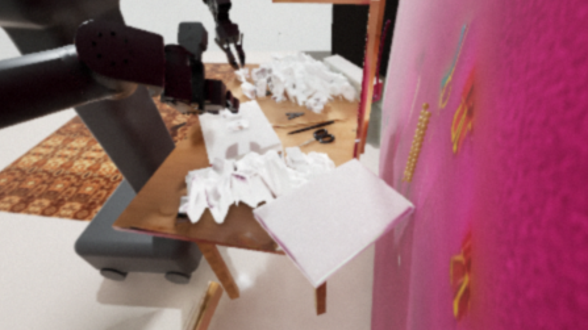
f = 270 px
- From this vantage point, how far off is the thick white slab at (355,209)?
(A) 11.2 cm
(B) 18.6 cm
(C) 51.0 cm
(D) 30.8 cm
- C
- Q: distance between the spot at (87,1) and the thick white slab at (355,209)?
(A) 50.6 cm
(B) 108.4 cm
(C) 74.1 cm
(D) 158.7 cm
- C
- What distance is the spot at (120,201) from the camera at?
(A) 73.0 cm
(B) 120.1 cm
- B
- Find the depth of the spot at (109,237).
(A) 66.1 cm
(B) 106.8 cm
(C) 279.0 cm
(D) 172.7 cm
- B
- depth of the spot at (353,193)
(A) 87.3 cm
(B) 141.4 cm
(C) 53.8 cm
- C
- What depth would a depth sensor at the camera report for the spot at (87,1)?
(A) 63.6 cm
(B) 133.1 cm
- A
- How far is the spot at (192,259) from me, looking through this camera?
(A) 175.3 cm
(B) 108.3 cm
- B
